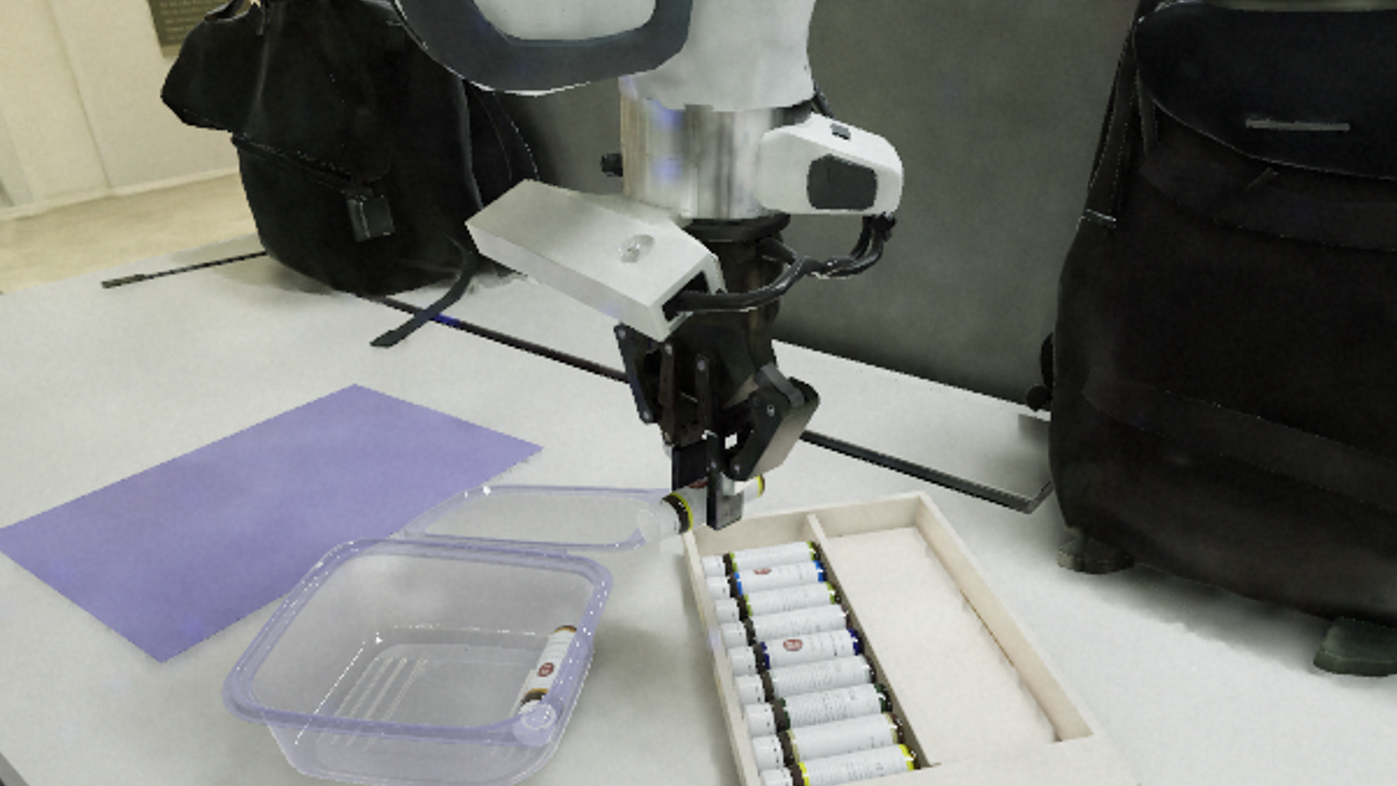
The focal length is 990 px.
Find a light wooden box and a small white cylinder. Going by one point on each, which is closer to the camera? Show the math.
Light wooden box: at (937, 610), depth ≈ 63.1 cm
Small white cylinder: at (875, 703), depth ≈ 52.7 cm
Depths: 52.7 < 63.1
Closer to the camera: small white cylinder
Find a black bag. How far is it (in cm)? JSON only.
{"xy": [328, 184], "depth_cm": 115.9}
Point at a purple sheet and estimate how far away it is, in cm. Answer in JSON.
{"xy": [221, 559], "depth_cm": 70.4}
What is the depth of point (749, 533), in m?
0.691
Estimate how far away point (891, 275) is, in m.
0.949
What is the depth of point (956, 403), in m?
0.899
